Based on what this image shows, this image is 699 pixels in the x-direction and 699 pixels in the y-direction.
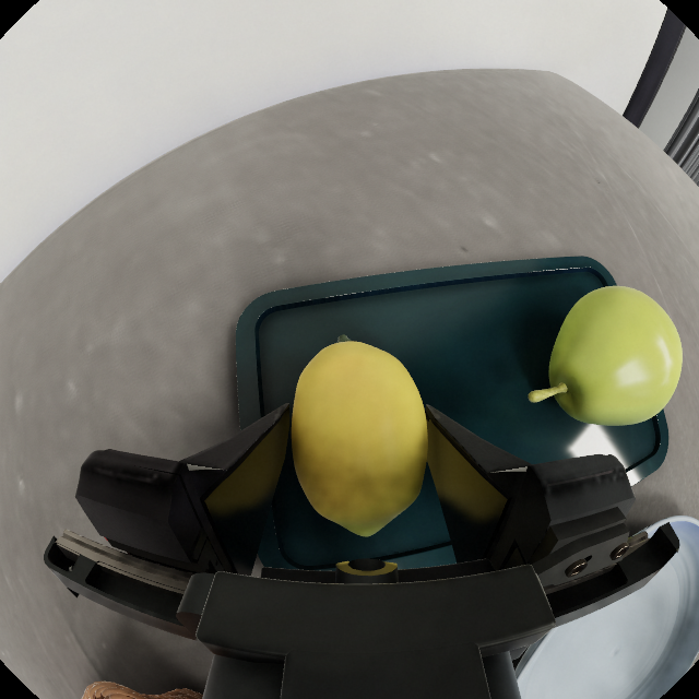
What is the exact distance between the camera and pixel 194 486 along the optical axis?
62 millimetres

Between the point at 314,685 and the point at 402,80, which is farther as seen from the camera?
the point at 402,80

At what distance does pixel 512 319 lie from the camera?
0.574ft

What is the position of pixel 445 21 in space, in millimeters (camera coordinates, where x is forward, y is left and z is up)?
(257, -129, 443)

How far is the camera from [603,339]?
10.9cm

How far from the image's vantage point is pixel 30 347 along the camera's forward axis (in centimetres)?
18.6

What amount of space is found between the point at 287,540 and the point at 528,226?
10.32 inches

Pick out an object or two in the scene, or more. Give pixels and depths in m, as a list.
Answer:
- green fruit [604,358]: 0.106 m
- yellow lemon [345,451]: 0.099 m

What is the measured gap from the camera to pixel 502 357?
16.7 centimetres

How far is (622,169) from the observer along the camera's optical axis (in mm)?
255

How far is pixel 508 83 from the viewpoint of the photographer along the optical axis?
33.0 centimetres

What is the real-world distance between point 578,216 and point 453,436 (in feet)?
0.819

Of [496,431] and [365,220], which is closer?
[496,431]

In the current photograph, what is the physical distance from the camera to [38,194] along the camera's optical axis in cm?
19.8

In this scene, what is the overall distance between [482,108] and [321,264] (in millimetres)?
304

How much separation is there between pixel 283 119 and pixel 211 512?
0.352 m

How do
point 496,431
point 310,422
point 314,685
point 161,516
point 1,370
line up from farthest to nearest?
point 1,370
point 496,431
point 310,422
point 161,516
point 314,685

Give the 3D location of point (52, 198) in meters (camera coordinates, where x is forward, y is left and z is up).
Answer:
(0.214, 0.321, 0.164)
